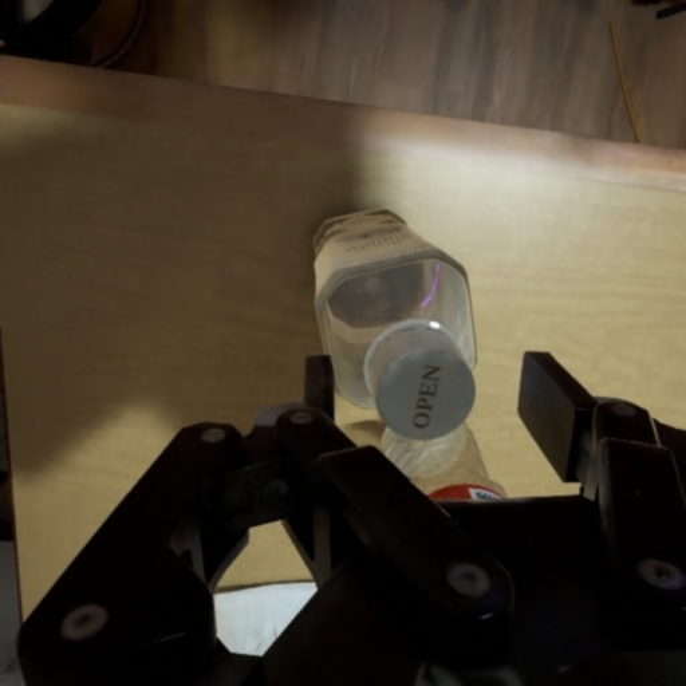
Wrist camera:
the point at (282, 283) observed depth: 37.2 cm
depth of the point at (109, 629): 7.0 cm
the plastic bottle at (355, 284) depth: 20.2 cm
the point at (587, 268) distance to camera: 37.9 cm
viewer distance to the point at (493, 213): 36.4 cm
camera-to-point at (385, 138) distance: 34.6 cm
the point at (375, 591) camera depth: 8.0 cm
the point at (235, 54) camera range: 100.4 cm
